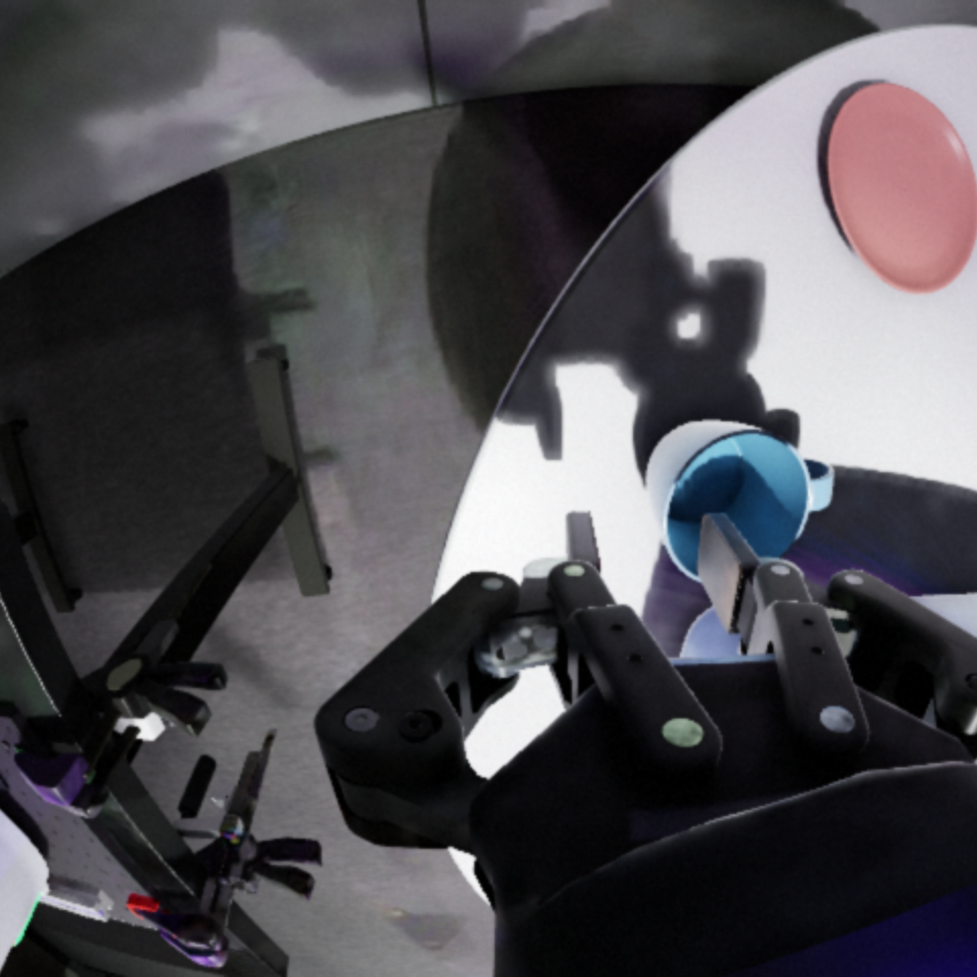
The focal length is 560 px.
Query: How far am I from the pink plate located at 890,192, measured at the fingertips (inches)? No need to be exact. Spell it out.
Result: Seven inches.
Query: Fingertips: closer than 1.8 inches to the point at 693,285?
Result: No.
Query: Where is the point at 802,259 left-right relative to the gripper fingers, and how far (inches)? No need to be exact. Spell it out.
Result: Three inches to the right.
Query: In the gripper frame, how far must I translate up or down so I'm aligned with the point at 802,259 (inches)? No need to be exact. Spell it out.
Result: Four inches up.
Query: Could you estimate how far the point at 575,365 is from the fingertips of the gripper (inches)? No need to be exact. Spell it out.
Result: Three inches.
